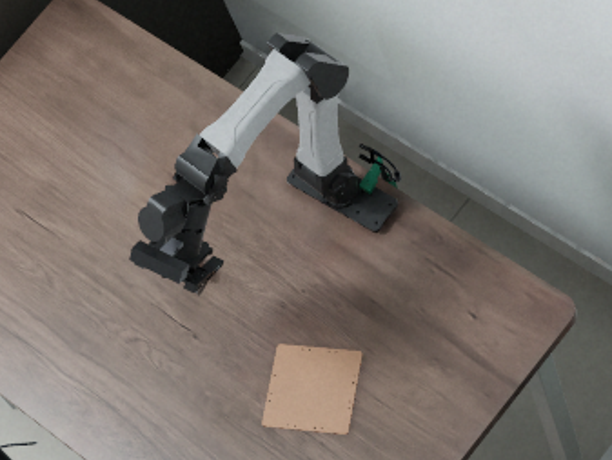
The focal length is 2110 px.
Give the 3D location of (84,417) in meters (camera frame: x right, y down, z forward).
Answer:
(-0.379, 0.320, 3.600)

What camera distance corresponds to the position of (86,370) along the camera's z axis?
11.938 ft

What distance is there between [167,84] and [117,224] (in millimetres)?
289

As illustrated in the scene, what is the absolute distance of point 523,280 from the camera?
3534 millimetres

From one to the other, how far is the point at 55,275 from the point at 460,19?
2.762ft

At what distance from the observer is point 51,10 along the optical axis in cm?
398.8

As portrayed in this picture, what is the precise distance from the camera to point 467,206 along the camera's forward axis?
4.462 meters

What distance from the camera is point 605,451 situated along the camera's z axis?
4.163m

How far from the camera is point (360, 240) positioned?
363.3 cm

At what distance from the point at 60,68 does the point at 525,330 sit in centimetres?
103.5

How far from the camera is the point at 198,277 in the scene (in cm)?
333.7

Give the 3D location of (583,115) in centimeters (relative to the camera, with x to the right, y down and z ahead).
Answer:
(48.0, -19.8, 368.6)

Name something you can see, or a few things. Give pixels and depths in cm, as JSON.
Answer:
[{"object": "tan board", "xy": [304, 379], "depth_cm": 353.9}]

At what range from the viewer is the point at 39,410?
11.892ft

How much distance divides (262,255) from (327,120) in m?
0.334
